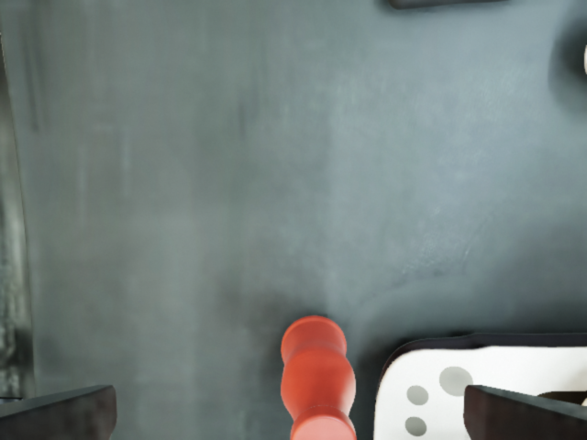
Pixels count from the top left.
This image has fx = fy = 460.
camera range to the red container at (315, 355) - 7 inches.
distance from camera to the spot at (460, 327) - 9 inches.
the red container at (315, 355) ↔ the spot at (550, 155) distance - 5 inches.
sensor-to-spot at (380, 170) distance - 8 inches.
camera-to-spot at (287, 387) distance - 7 inches.
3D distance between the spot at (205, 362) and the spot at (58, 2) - 7 inches.
